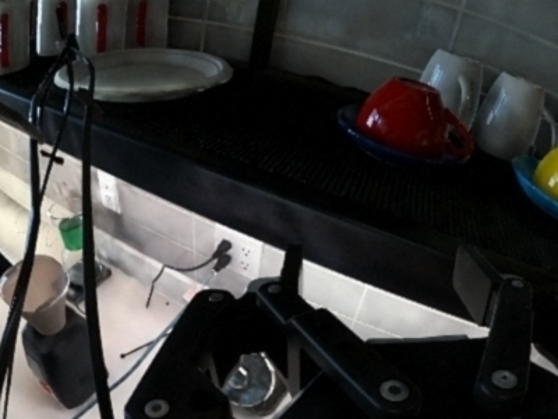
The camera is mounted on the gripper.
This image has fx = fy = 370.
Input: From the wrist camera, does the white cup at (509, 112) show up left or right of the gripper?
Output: right
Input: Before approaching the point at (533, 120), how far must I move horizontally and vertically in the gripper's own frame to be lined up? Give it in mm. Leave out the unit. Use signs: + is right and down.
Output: [233, -55]
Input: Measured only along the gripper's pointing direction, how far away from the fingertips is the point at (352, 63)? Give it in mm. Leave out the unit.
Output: 404
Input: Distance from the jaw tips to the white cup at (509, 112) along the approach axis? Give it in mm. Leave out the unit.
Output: 252
